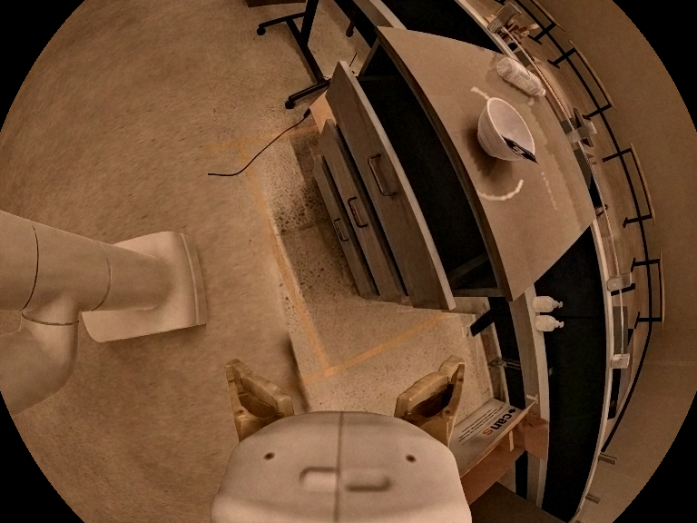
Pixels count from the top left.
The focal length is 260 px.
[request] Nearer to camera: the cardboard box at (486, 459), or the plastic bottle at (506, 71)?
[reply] plastic bottle
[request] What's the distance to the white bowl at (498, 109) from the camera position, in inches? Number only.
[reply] 14.8
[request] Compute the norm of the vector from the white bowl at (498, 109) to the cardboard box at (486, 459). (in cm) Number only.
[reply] 192.5
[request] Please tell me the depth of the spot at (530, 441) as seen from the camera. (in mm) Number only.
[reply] 1005
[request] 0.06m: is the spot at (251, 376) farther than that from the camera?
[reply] yes
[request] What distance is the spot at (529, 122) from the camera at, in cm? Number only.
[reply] 49.6
